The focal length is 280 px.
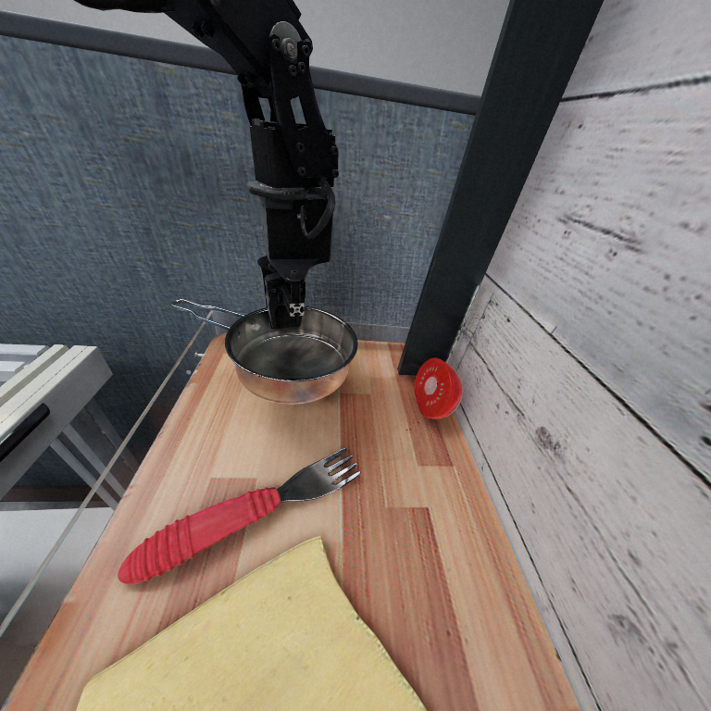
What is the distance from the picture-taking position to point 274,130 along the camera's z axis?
0.158 meters

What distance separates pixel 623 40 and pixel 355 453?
0.895 ft

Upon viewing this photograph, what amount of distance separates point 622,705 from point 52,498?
0.997 metres

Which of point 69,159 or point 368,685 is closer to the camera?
point 368,685

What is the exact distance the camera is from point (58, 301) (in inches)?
14.04

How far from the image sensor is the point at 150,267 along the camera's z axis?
1.103 feet

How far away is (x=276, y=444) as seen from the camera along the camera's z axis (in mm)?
218

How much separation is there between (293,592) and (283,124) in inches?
9.95

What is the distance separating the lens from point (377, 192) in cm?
30.1

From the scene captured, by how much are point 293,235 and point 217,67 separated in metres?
0.175

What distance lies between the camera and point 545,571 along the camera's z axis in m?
0.154

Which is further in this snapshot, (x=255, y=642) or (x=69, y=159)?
(x=69, y=159)

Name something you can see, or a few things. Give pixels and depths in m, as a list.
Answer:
- red toy food [436,394]: 0.246 m
- fork [159,548]: 0.147 m
- silver pot [303,369]: 0.230 m

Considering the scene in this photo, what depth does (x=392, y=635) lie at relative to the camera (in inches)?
5.59

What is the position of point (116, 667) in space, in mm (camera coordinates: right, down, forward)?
(-102, 134, 118)

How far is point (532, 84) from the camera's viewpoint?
0.514 feet

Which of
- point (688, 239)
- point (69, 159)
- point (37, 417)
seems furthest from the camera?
point (69, 159)

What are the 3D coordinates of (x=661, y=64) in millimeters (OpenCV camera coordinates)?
(125, -119, 113)
